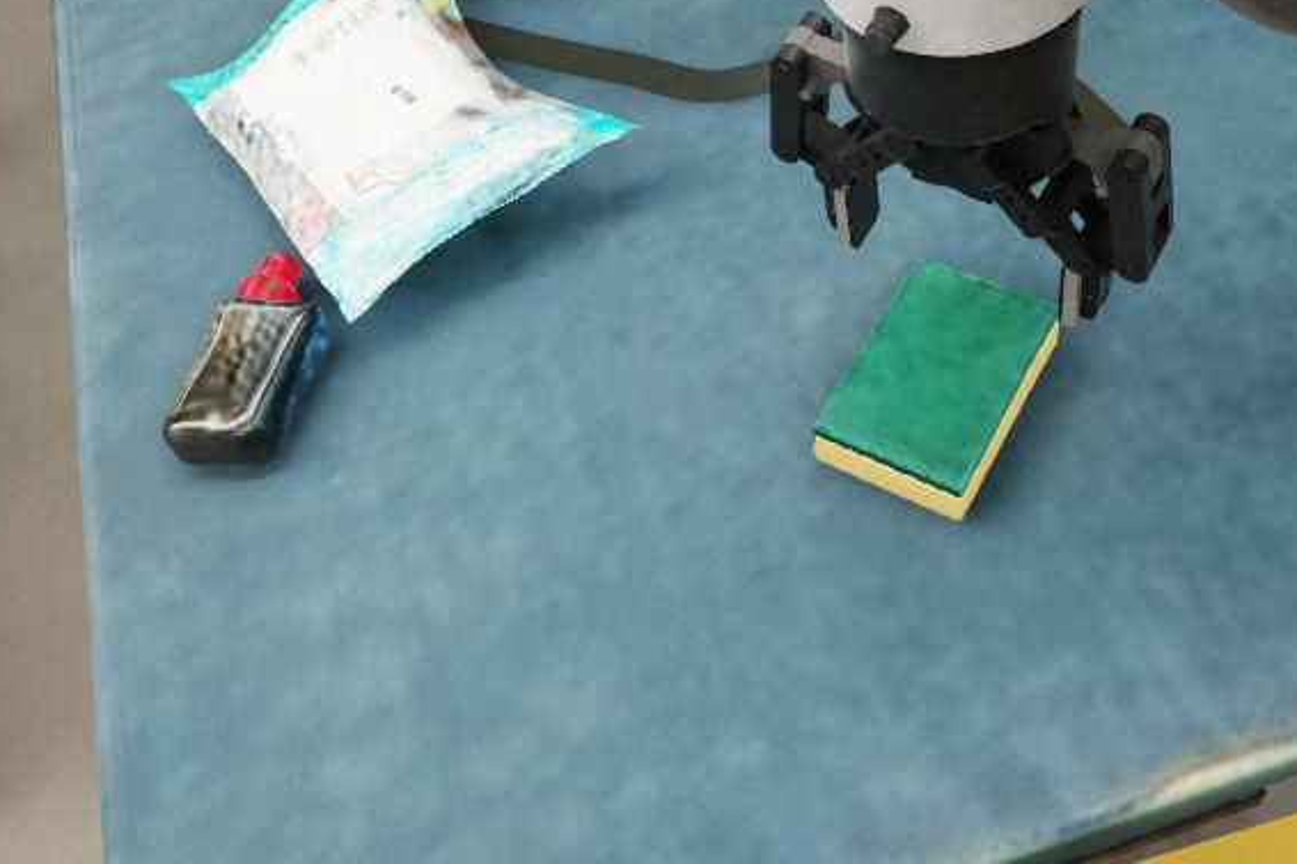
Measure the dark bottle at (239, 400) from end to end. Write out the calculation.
Real size ≈ 8.1 cm
Edge pixels: (209, 467), (285, 300)
Size in pixels = √((285 - 209)² + (467 - 300)²) = 183 px
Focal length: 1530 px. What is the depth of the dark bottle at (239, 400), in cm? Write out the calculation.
Depth = focal length × real size / size in pixels = 1530 × 8.1 / 183 = 67.7 cm
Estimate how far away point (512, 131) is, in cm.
69.7
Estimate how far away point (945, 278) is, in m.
0.661
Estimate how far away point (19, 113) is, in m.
2.017
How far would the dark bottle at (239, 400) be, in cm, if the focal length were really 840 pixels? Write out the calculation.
Depth = focal length × real size / size in pixels = 840 × 8.1 / 183 = 37.2 cm
